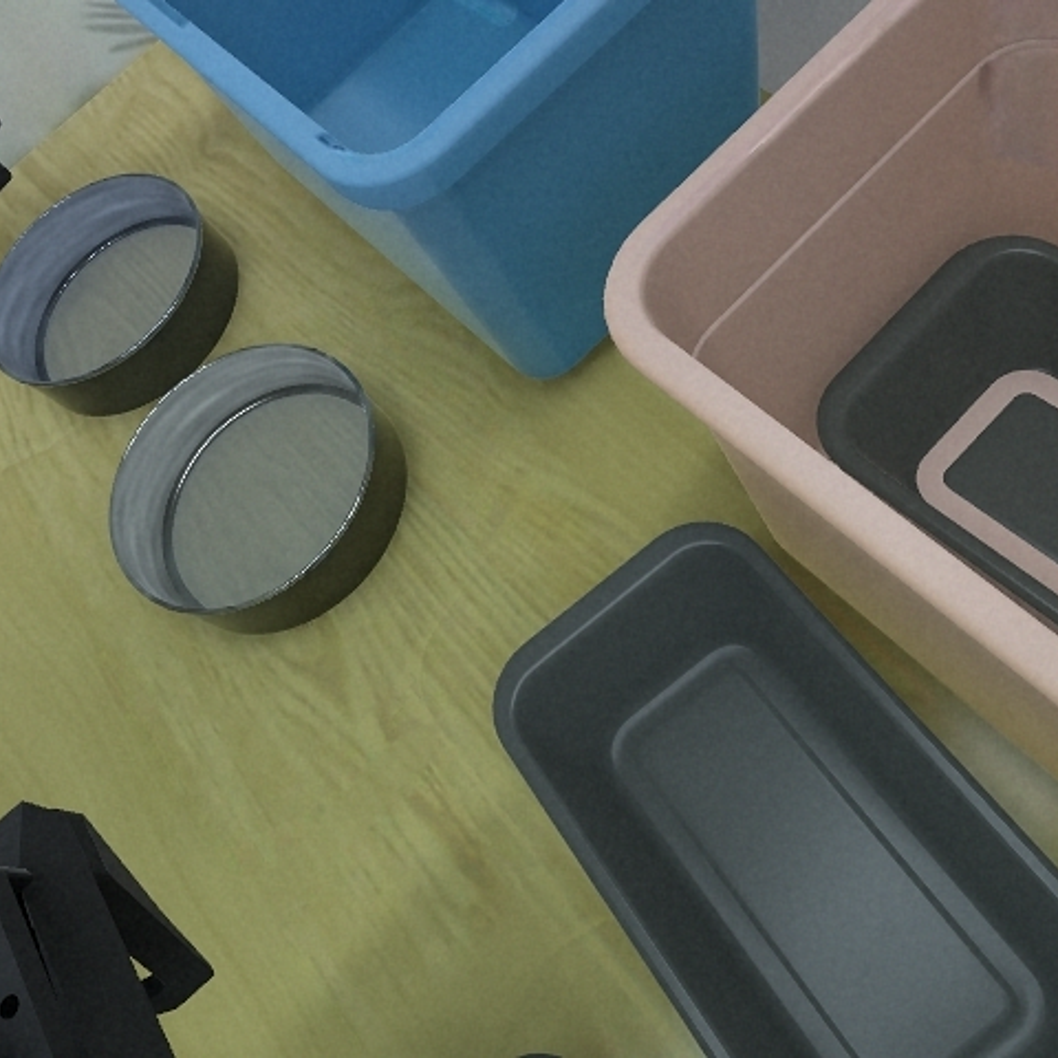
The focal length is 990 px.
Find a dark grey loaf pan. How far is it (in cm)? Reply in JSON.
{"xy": [891, 393], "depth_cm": 40.8}
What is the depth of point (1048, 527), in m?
0.405
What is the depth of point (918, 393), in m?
0.417
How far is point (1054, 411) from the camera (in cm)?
42.4
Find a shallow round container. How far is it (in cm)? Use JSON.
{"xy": [221, 523], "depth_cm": 52.8}
